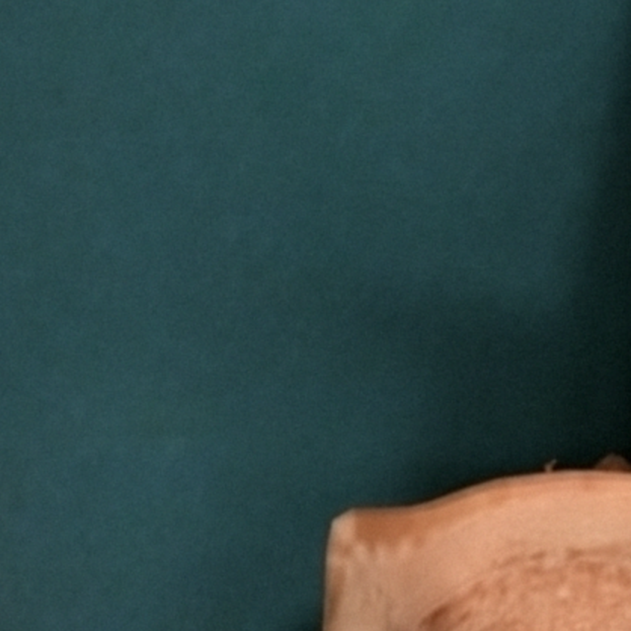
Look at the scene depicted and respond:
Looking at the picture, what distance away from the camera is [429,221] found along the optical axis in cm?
16.4

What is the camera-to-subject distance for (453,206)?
16.2cm

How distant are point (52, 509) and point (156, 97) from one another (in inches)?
4.30

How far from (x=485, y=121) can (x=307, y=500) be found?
10.2cm

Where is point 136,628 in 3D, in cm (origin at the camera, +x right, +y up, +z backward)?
(-4.7, -8.2, -23.1)

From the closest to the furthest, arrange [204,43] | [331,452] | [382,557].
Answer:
[382,557], [204,43], [331,452]

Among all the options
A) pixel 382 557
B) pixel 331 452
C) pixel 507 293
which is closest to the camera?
pixel 382 557

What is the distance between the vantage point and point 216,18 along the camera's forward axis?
146mm

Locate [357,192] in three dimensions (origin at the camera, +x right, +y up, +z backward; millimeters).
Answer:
(8, 25, -162)

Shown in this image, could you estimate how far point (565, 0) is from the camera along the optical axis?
14.0 cm

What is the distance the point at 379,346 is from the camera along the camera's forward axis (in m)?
0.180

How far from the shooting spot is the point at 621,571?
144mm

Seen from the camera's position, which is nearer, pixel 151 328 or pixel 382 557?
pixel 382 557

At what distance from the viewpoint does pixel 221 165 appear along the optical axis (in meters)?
0.161

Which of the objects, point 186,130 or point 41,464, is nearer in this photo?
point 186,130

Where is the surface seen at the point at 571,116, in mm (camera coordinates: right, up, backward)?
(49, 38, -150)

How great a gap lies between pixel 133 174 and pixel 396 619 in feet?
0.312

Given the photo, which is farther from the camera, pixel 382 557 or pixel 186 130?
pixel 186 130

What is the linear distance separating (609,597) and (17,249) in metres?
0.132

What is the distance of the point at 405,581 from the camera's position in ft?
0.402

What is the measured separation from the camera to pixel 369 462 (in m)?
0.197

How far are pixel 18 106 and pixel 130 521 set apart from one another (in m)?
0.105

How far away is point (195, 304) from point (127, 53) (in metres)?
0.054
